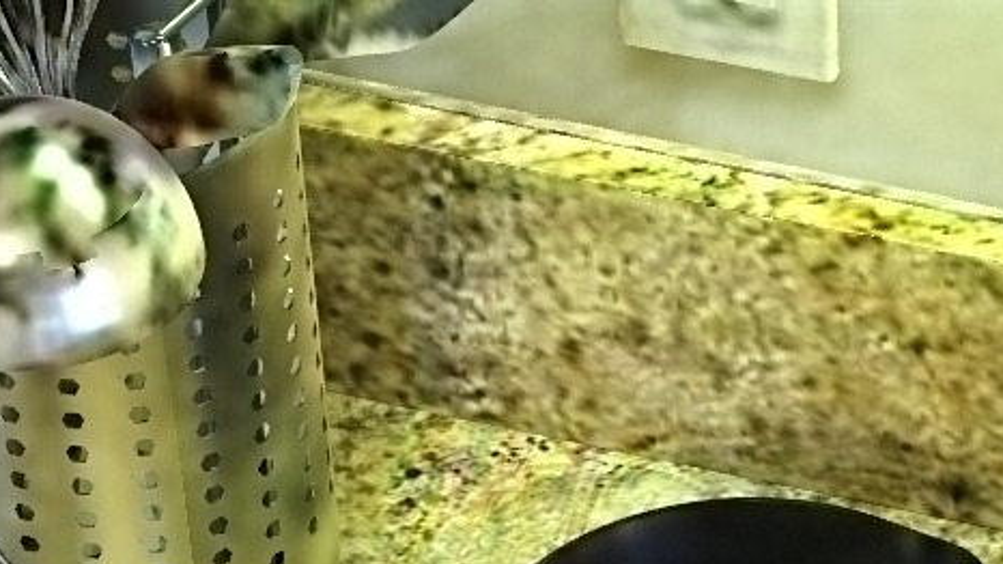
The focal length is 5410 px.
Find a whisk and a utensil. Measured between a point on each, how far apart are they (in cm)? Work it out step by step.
Whisk: pixel (63, 87), depth ≈ 149.2 cm
Utensil: pixel (227, 108), depth ≈ 143.4 cm
Offset in the image plane ≈ 5.1 cm
Depth offset = 149.2 - 143.4 = 5.8 cm
Distance = sqrt(offset in the image plane^2 + depth offset^2) = sqrt(5.1^2 + 5.8^2) = 7.7 cm
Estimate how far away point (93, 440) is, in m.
1.50
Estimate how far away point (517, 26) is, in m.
1.60
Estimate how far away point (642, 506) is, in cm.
163.2
